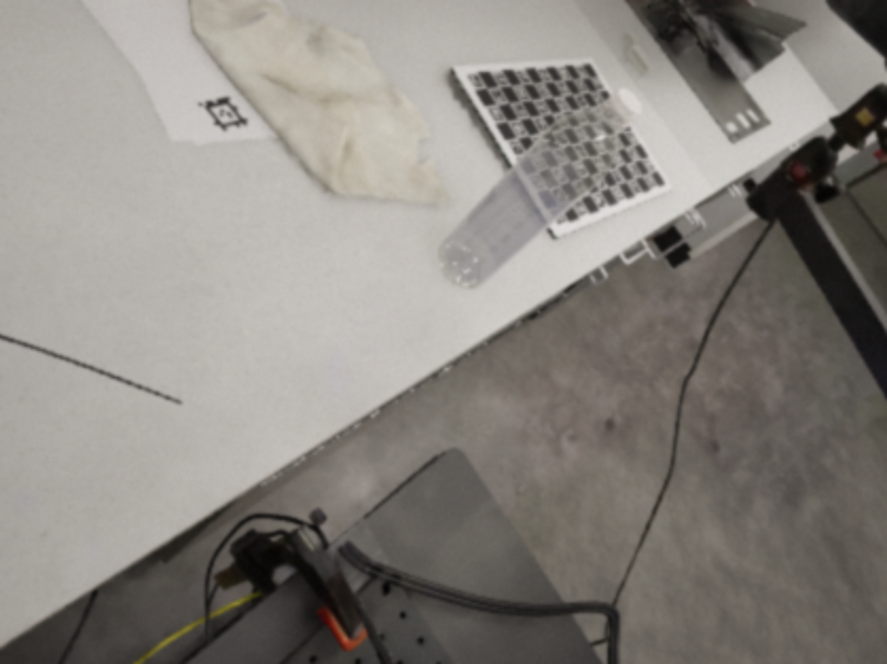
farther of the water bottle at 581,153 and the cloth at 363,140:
cloth
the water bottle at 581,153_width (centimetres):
7
